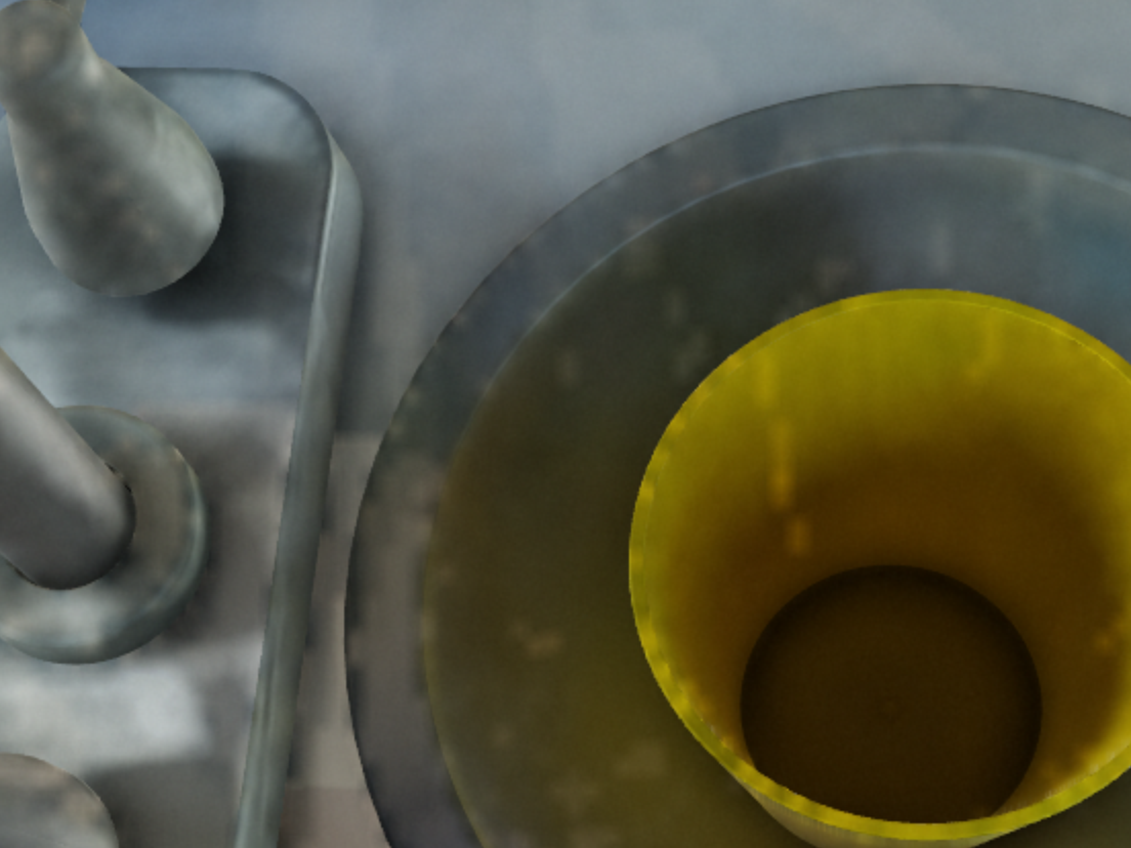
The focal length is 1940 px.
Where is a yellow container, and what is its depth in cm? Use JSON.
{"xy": [900, 674], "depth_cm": 33.6}
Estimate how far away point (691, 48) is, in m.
0.307
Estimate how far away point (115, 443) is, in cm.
27.7
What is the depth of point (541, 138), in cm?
30.7
